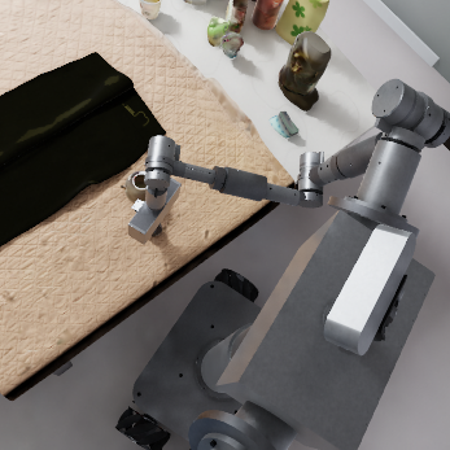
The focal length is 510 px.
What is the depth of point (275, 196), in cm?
113.3
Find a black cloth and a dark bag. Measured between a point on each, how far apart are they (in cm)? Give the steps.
Black cloth: pixel (30, 183), depth ≈ 128.2 cm
Dark bag: pixel (307, 59), depth ≈ 142.1 cm
Gap in the image plane ≈ 79.4 cm
Depth gap = 142.1 - 128.2 = 13.9 cm
Distance = √(gap in the image plane² + depth gap²) = √(79.4² + 13.9²) = 80.6 cm
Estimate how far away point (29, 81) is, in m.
1.373
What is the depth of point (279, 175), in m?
1.435
